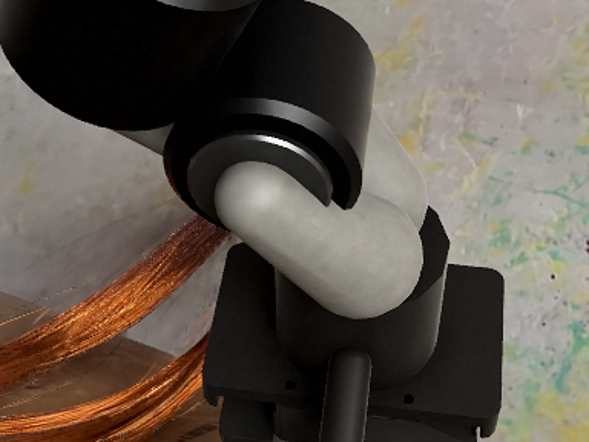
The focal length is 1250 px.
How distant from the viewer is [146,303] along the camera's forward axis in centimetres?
89.1

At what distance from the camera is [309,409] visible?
427 mm

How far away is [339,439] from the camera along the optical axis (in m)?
0.390

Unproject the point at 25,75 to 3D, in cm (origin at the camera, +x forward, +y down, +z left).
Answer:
(33.5, -3.9, 7.3)

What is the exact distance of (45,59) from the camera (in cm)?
32.7

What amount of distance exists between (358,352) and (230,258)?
0.078 metres

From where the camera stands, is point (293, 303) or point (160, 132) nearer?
point (160, 132)

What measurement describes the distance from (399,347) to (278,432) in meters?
0.060

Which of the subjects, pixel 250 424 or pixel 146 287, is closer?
pixel 250 424

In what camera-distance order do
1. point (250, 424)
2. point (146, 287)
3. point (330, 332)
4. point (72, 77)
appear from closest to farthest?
point (72, 77)
point (330, 332)
point (250, 424)
point (146, 287)

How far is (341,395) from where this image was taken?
0.397 m

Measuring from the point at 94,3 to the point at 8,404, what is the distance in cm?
54.1

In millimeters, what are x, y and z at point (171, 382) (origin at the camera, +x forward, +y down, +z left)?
(791, 103, 78)

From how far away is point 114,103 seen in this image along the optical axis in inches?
13.09

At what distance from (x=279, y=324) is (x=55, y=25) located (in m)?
0.151

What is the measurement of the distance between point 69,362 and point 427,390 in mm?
502

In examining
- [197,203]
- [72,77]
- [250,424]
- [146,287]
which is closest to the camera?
[72,77]

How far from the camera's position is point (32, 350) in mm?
865

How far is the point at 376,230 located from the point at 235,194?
2.03 inches

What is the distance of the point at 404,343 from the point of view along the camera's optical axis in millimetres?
409

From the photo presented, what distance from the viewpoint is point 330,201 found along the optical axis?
0.355 metres

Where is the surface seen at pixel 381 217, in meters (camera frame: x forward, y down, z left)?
(0.376, -0.001, -0.026)

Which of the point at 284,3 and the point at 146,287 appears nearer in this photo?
the point at 284,3
